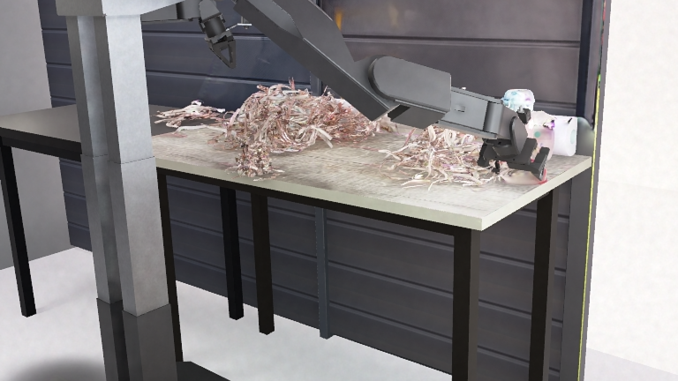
Does the camera see point column 576, row 313 at a greater distance than the strips at column 191, row 109? Return a boolean.
False
Is point column 504, row 3 or point column 284, row 56 the nearer one? Answer in a sentence.
Measured from the camera, the closer of point column 504, row 3 and point column 284, row 56 is point column 504, row 3.
Tell me the distance from the camera to point column 492, row 345. Report lengths in m. Tell me briefly.
The camera depth at point column 492, row 345 is 2.18m.
Distance from point column 504, row 3 to the strips at column 191, row 109, in m? Answer in a sentence.
Measured in 3D, the distance from the strips at column 191, row 109 to point column 504, row 3 is 1.15m.
Does the camera see point column 383, row 117 at a greater distance than point column 308, row 235? Return a boolean.
False
What is the Euclidean distance between point column 284, row 56 and point column 385, row 20, in m? Tell me briefly.
Point column 284, row 56 and point column 385, row 20 are 0.42m apart.
